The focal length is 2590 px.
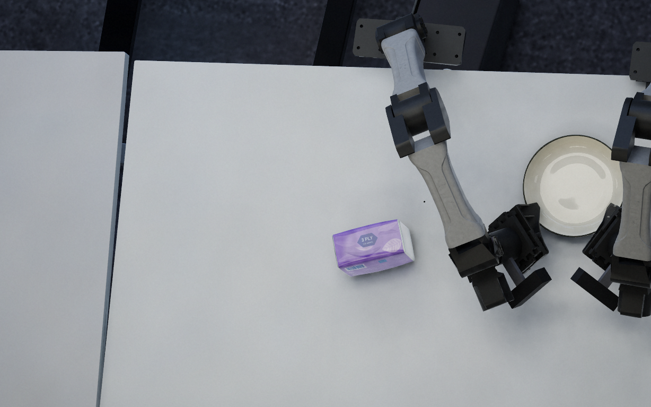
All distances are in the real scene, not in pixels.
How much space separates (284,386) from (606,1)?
49.36 inches

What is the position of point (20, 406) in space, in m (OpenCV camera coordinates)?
(-0.552, 0.366, 4.679)

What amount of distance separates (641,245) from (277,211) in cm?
76.1

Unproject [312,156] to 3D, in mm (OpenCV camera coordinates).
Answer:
(-23, -84, 4652)

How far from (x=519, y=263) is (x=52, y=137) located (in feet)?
3.041

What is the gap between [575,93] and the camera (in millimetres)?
4562

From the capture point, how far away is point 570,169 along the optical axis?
4528 millimetres

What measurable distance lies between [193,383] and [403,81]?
70.5cm

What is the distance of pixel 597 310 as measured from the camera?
448.2cm

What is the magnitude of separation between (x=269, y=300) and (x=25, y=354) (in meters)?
0.463

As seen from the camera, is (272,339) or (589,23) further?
(589,23)

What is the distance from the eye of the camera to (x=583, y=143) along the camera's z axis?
4523 mm

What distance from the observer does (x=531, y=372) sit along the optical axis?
4.488 m

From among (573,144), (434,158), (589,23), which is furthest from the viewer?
(589,23)

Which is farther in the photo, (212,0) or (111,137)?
(212,0)

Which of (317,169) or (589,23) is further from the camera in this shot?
(589,23)

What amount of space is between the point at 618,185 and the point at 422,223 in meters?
0.354

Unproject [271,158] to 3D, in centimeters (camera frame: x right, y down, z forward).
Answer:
(-9.7, -8.0, 466.9)

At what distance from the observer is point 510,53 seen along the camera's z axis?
5.383 m

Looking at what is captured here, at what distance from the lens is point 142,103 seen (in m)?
4.746

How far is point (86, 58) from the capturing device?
477.5cm

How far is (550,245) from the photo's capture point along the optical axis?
14.836ft

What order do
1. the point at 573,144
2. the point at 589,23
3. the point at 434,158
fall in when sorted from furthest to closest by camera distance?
the point at 589,23
the point at 573,144
the point at 434,158
